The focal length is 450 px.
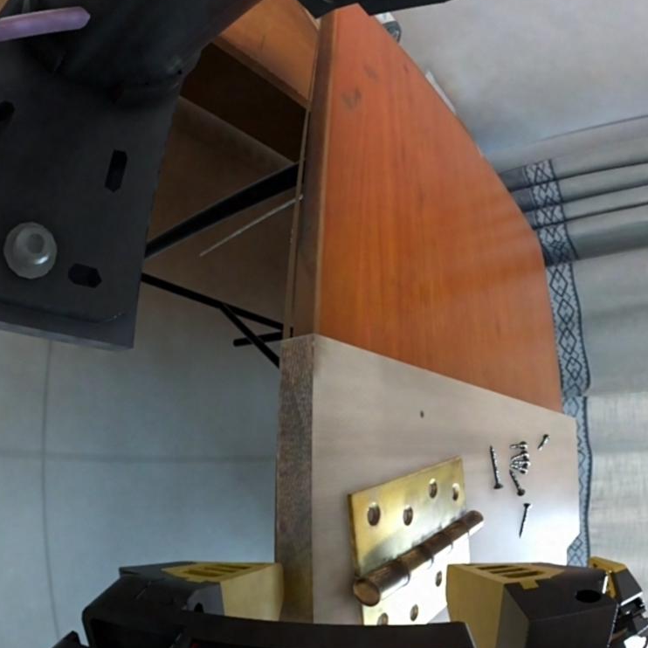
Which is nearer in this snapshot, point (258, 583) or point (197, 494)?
point (258, 583)

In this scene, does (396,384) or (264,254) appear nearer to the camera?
(396,384)

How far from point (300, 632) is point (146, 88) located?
14.9cm

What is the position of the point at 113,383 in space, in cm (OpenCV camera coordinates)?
(-43.1, 11.8, 84.2)

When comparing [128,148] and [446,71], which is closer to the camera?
[128,148]

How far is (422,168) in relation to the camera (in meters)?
0.35

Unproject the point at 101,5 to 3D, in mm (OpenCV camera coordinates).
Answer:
(-60, -82, 87)

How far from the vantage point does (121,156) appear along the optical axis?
127 mm

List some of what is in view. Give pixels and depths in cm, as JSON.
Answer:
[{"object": "brass door hinge", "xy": [440, 524], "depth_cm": 20.0}]

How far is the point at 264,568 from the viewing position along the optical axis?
0.12m

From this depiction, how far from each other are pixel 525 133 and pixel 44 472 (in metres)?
1.55

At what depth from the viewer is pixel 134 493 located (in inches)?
32.58

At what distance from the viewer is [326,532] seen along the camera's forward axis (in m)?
0.14

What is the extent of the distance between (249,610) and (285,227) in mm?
1263

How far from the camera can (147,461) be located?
0.87 metres

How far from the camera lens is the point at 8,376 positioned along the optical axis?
0.67 m

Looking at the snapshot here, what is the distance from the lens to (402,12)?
2.810 feet

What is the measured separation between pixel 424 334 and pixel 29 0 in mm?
284
